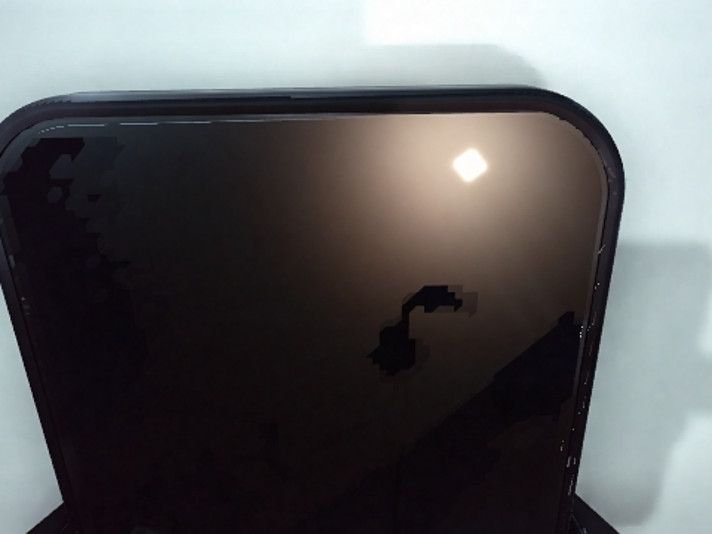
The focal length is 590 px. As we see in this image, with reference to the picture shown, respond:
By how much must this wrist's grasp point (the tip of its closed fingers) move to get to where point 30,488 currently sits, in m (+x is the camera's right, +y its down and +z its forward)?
(-0.059, 0.000, 0.010)

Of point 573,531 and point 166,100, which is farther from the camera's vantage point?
point 573,531

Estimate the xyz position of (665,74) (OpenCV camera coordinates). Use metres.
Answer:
(0.045, -0.028, 0.085)

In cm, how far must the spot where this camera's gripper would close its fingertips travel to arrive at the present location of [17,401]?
6.0

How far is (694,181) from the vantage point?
0.300ft

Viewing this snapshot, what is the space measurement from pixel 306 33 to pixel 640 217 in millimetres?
59

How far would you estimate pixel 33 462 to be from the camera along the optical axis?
11.4 cm

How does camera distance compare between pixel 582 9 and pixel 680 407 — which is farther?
pixel 680 407

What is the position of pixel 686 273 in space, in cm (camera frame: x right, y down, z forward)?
(5.5, 0.1, 9.8)

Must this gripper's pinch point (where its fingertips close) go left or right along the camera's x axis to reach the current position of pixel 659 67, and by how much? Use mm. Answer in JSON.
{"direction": "right", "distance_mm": 50}

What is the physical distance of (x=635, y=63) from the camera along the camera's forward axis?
8.5 cm

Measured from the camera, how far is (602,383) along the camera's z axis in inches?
4.18

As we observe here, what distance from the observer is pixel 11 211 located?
7.4 cm

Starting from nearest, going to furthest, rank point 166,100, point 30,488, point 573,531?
point 166,100
point 573,531
point 30,488

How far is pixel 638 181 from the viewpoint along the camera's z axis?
9.1 centimetres

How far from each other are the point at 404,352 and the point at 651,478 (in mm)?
68

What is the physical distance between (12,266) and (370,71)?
0.06 metres

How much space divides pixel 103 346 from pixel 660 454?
10.2 cm

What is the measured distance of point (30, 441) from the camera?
0.369 ft

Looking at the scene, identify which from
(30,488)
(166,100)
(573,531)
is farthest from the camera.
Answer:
(30,488)

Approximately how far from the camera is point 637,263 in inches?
3.81

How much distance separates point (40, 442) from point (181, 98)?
0.08m

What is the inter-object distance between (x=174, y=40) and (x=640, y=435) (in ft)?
0.35

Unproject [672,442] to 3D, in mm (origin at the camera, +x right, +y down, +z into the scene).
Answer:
(60, 33, 111)

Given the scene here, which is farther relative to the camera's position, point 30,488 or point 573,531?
point 30,488

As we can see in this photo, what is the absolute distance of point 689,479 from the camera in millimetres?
115
